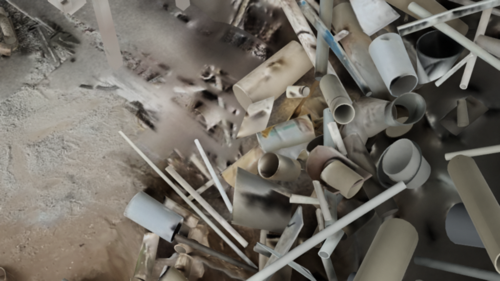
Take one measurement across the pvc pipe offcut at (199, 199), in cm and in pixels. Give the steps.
Actual size ≈ 36.5 cm
Opposite edges: (167, 167), (247, 245)
Size in pixels = √((247 − 167)² + (245 − 167)²) = 112 px
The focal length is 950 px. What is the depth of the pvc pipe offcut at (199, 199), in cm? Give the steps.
Depth = focal length × actual size / size in pixels = 950 × 36.5 / 112 = 309.6 cm
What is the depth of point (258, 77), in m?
3.00
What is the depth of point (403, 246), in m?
2.46
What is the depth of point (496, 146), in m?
2.50
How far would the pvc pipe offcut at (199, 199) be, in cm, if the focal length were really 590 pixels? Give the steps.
Depth = focal length × actual size / size in pixels = 590 × 36.5 / 112 = 192.3 cm
